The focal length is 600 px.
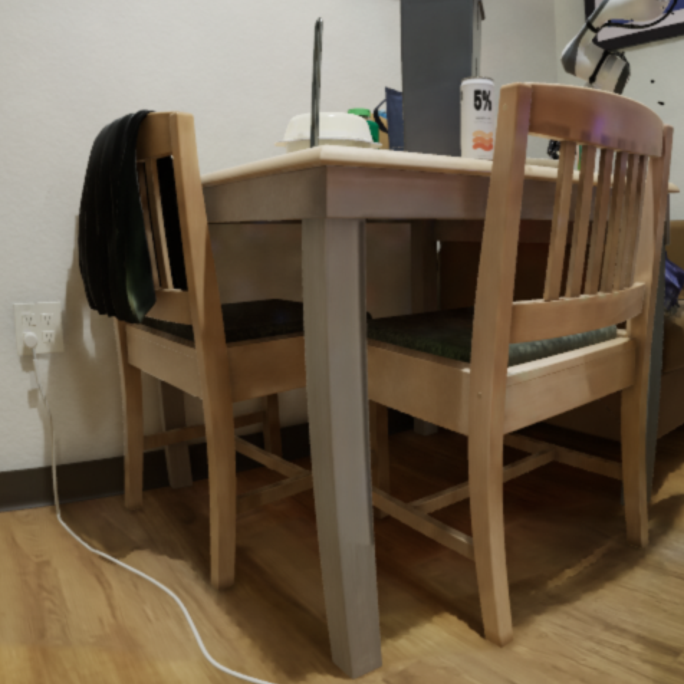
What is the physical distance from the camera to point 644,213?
993mm

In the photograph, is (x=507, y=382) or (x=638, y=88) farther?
(x=638, y=88)

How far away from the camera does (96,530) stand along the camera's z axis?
1.29 m

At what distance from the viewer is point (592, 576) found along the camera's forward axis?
3.402 ft

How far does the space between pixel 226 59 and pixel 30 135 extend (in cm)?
56.7

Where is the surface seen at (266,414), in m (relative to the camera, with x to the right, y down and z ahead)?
(-0.213, 0.205, 1.663)

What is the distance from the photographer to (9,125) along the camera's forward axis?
3.964 feet

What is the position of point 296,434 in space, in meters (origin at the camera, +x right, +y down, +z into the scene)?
(-0.138, 0.277, 1.773)

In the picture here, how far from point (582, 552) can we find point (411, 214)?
0.82 meters

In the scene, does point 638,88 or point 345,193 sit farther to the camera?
point 638,88

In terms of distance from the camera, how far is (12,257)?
127.4 cm

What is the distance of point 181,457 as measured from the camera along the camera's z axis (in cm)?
154.5

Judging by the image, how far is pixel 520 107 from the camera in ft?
2.32

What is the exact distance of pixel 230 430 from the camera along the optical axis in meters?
1.07

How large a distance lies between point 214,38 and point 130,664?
4.762ft

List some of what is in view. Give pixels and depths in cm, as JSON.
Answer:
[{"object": "black cloth", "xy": [102, 266], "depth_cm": 105.0}, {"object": "wooden chair", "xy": [472, 390], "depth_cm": 84.9}]

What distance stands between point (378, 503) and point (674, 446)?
104.9cm

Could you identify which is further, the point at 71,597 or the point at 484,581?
the point at 71,597
